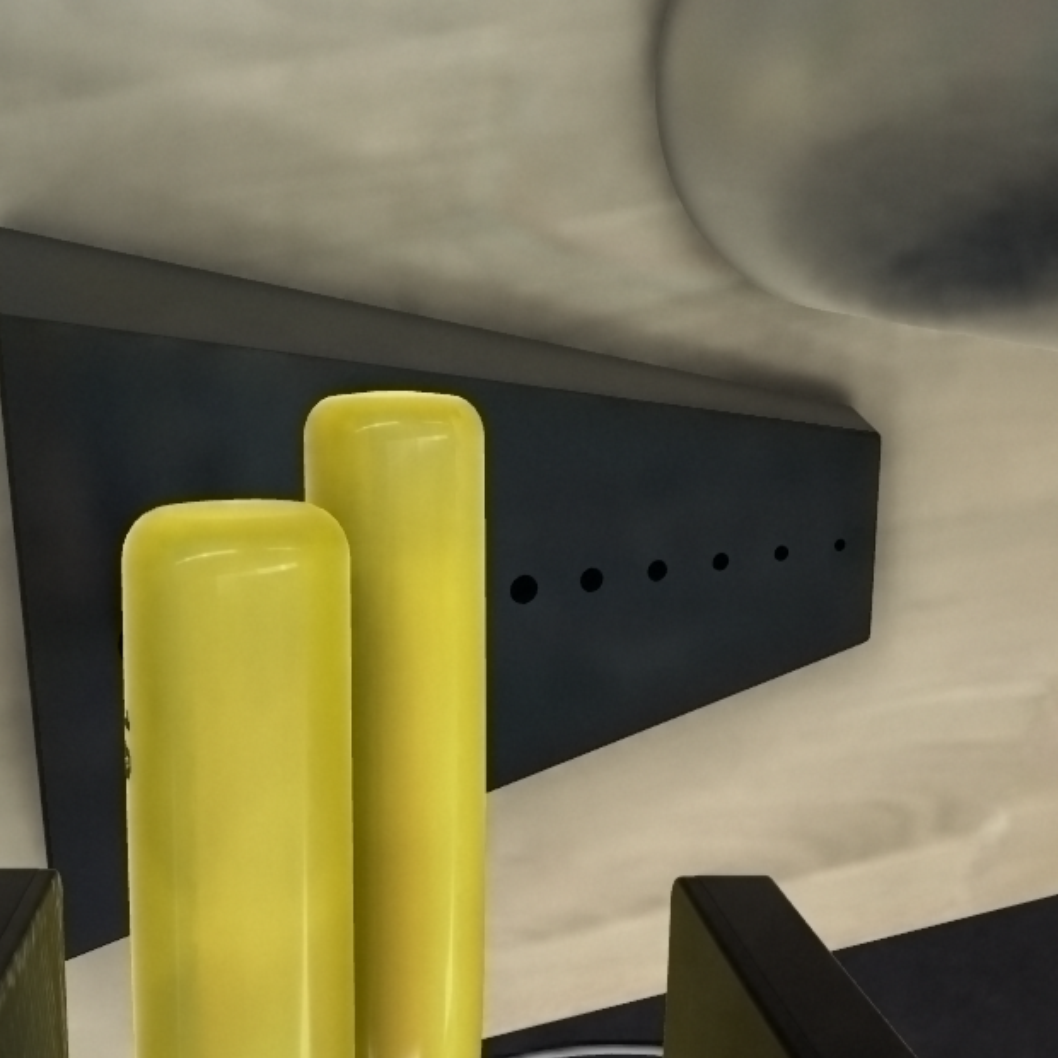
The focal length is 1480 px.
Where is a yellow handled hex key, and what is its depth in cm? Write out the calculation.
Location: (231, 1023)
Edge pixels: (128, 867), (353, 864)
Span in pixels = sqrt((353 - 128)^2 + (867 - 864)^2) = 225 px
Actual span: about 1.9 cm
Depth = focal length * actual span / span in pixels = 1480 * 1.9 / 225 = 12.5 cm
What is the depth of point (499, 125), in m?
0.315
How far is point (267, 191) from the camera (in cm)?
31.1
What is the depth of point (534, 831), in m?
0.359
